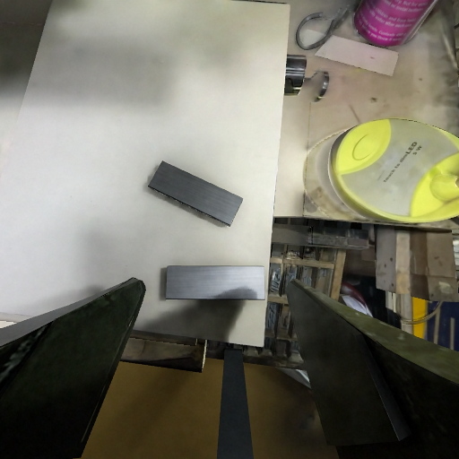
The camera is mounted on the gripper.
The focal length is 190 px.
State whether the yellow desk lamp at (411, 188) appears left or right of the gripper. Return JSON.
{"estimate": "right"}
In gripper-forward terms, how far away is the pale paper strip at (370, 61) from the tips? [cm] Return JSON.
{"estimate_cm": 33.3}
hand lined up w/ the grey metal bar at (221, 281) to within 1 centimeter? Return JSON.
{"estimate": false}
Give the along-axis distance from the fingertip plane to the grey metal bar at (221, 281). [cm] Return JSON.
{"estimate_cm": 1.3}
